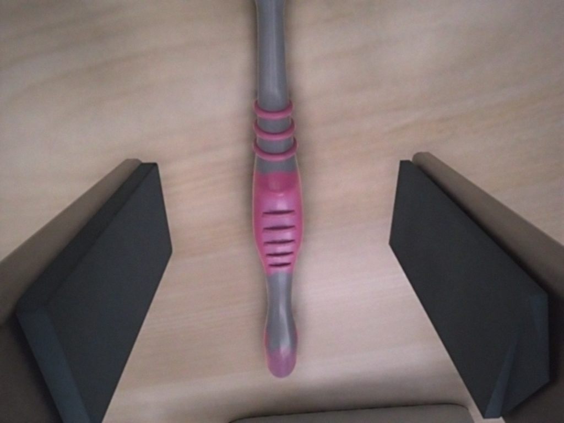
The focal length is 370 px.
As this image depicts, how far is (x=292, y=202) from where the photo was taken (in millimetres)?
90

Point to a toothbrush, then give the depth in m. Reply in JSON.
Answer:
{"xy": [283, 200], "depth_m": 0.087}

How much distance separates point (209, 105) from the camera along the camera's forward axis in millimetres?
84

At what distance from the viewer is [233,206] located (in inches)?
4.13

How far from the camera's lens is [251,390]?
186mm

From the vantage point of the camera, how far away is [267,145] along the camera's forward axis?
82 mm

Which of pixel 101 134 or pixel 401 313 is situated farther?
pixel 401 313

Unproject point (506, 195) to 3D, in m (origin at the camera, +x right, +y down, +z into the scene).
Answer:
(0.064, -0.005, 0.107)

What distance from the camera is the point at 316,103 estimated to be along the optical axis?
0.09 meters

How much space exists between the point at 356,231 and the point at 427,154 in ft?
0.14

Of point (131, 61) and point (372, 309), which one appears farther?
point (372, 309)

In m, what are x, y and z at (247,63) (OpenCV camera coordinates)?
(-0.007, -0.031, 0.078)

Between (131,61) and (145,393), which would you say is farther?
(145,393)

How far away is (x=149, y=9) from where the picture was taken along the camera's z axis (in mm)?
71

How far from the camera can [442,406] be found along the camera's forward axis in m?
0.21

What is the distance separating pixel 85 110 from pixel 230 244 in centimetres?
5.4

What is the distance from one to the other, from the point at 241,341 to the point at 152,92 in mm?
108
